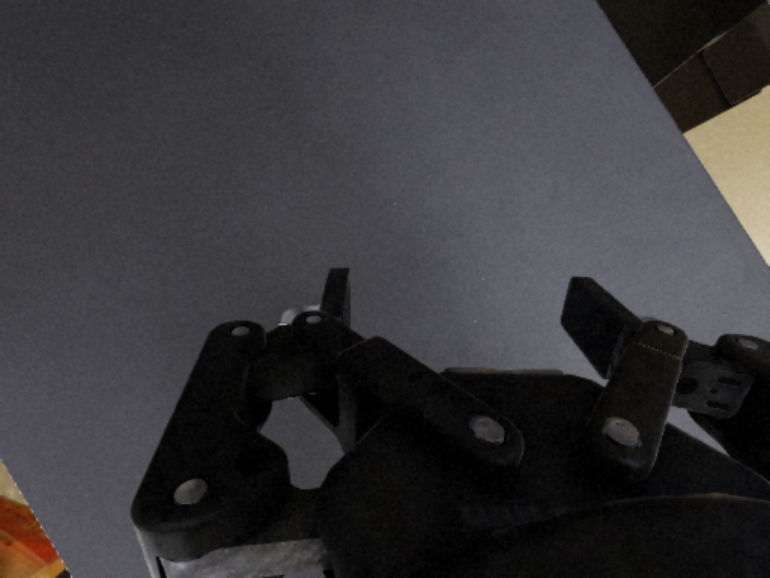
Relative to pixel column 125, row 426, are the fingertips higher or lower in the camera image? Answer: The fingertips are higher in the camera image.
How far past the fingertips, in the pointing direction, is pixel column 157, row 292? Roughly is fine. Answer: About 19 centimeters, forward only.
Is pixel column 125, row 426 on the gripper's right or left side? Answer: That's left.
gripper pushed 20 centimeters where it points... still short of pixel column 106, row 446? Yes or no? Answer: no
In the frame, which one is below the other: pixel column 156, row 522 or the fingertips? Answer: Pixel column 156, row 522 appears below the fingertips in the frame.
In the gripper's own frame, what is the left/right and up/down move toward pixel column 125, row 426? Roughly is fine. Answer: Aligning the claw with pixel column 125, row 426 in the end effector's frame takes 28 centimeters to the left and 22 centimeters down.
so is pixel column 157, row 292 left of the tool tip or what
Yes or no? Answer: yes
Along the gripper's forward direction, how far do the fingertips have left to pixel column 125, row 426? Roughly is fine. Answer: About 15 centimeters, forward only.
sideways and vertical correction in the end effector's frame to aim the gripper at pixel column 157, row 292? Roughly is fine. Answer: It's 24 centimeters to the left and 10 centimeters down.
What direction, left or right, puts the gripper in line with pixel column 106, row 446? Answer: I'd say left.
